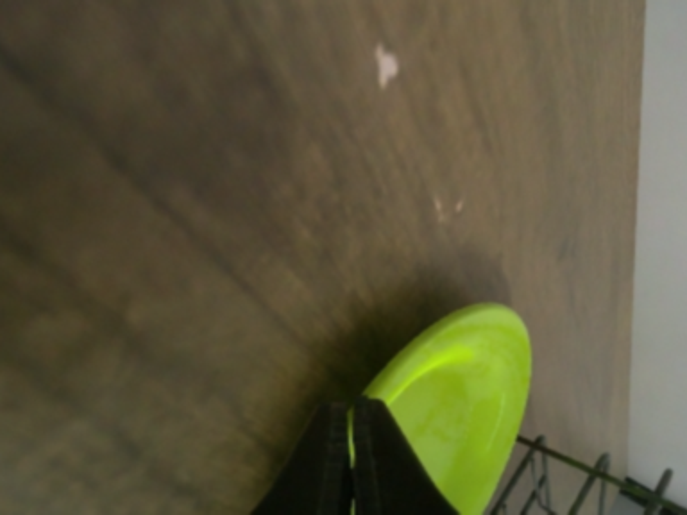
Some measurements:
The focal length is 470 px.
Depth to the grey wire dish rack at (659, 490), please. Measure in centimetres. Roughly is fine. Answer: 22
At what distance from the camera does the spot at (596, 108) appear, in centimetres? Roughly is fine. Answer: 23
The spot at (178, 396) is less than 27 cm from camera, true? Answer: Yes.
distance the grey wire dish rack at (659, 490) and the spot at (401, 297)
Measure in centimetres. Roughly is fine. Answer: 18
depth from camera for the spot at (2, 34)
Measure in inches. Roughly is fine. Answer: 3
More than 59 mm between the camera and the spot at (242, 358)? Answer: Yes.
